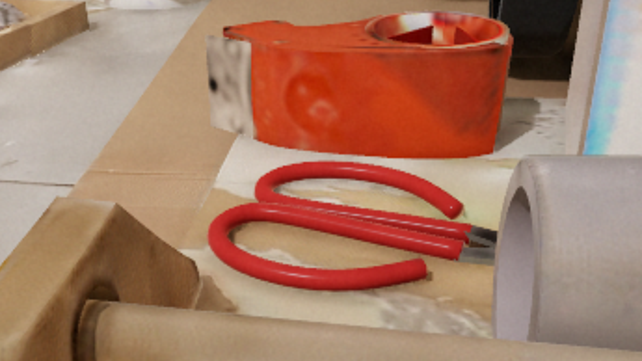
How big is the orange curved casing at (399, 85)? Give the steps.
True size ~ 16.1 cm
Edges: (208, 85), (505, 85)
Size in the image = 505 - 208 = 297 px
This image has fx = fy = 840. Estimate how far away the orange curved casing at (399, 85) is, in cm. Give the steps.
Depth = focal length * true size / size in the image = 840 * 16.1 / 297 = 45.5 cm
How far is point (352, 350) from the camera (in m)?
0.211
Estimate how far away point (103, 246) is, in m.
0.243
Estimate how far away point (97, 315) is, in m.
0.230
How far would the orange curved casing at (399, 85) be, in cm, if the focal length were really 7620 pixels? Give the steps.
Depth = focal length * true size / size in the image = 7620 * 16.1 / 297 = 413.1 cm
